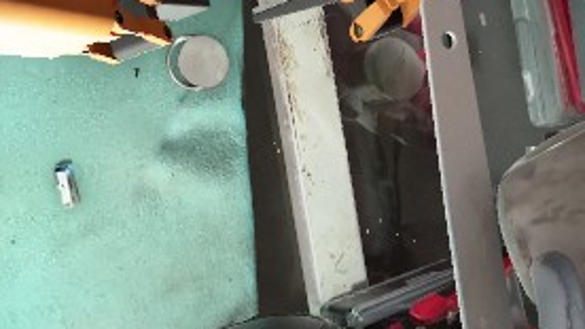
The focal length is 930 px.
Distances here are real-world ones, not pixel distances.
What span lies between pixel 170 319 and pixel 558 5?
0.393 meters

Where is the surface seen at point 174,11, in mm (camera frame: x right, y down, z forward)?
(-59, -77, 462)

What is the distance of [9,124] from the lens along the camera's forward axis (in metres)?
0.578

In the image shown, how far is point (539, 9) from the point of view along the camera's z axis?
76.4cm

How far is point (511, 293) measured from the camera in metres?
0.717

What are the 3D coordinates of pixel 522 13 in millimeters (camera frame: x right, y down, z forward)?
(193, -127, 788)

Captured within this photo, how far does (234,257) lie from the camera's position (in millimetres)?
651

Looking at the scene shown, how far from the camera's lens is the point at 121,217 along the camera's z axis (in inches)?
24.07

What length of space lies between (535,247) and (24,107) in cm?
41.9

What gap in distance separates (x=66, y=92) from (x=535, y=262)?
0.424 m

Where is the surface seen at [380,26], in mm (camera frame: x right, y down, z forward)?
(39, -62, 419)

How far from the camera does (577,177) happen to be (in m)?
0.250

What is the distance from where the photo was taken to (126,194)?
0.614m

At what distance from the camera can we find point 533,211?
0.243 m

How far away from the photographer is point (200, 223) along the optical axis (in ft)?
2.099
